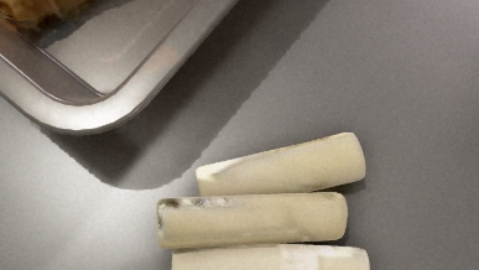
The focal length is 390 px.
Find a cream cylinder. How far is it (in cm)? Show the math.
Location: (180, 213)
Endpoints: (157, 223), (347, 215)
Size in the image = √((347 - 157)² + (223 - 215)²) = 190 px
Actual size ≈ 7.8 cm
Depth = focal length · actual size / size in the image = 390 · 7.8 / 190 = 16.0 cm
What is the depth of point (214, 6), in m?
0.150
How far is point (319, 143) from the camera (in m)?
0.170
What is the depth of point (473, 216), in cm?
17.6
